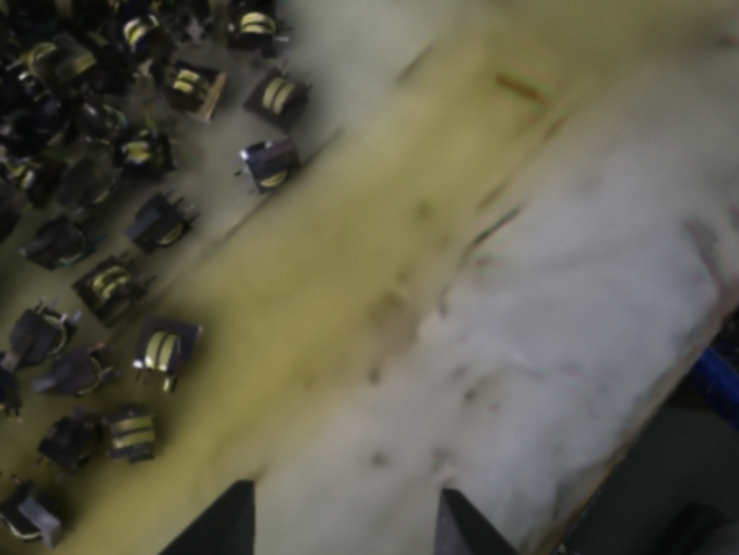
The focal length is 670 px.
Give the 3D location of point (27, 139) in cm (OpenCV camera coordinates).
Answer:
(-9.7, -3.9, 18.9)

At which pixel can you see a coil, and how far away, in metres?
(267, 171), 0.185 metres

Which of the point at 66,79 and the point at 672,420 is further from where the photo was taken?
the point at 672,420

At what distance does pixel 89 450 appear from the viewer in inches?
6.83

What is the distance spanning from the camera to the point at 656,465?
888 millimetres

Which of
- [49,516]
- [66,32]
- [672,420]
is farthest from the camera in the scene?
[672,420]

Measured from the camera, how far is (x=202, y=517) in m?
0.091

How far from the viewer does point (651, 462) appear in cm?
88.9

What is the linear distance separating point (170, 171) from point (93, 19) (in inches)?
1.94

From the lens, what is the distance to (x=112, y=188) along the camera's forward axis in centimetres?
19.0

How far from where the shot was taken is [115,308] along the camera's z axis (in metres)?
0.183

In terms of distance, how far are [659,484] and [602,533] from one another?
0.101 metres

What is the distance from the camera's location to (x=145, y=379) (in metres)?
0.183

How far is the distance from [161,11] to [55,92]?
0.045 meters

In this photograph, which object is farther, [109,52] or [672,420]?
[672,420]

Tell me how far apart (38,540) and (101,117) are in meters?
0.114

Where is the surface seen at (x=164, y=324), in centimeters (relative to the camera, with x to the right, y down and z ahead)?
(-5.6, 1.3, 18.2)

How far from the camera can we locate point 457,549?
9.2 centimetres
